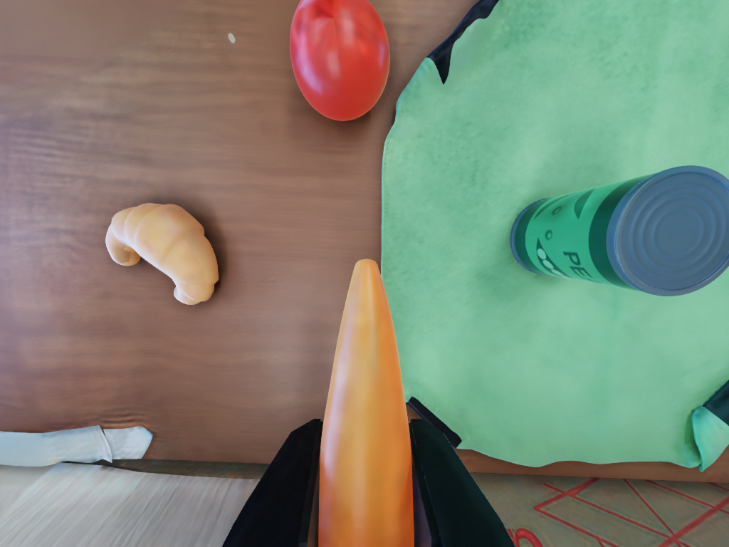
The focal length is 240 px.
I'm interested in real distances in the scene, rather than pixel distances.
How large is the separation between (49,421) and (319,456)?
225mm

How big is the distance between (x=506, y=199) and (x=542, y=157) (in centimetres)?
3.0

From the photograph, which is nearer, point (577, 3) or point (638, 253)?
point (638, 253)

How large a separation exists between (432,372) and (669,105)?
203 mm

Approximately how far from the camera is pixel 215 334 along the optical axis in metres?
0.152

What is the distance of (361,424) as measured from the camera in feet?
0.198

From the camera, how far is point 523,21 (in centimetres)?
12.8

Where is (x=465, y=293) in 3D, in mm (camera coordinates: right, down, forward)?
(63, 12, 147)

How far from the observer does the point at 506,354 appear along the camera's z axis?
0.500ft

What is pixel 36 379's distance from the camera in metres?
0.156

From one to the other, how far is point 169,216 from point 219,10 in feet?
0.377

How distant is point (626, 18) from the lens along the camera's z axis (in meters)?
0.128

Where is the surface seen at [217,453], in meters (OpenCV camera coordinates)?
(-0.101, 0.123, 0.164)

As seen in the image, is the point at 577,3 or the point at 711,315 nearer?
the point at 577,3

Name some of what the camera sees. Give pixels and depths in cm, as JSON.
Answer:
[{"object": "red round toy fruit", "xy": [352, 58], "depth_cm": 9.5}, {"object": "curved toy food", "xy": [142, 236], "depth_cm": 11.8}, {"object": "orange carrot", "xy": [375, 447], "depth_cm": 6.0}, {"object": "green can", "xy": [658, 233], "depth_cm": 8.3}, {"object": "white strip", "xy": [43, 444], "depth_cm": 15.7}]

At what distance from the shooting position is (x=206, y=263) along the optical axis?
0.132 m

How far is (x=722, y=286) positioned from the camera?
147 mm

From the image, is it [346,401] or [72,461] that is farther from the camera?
[72,461]
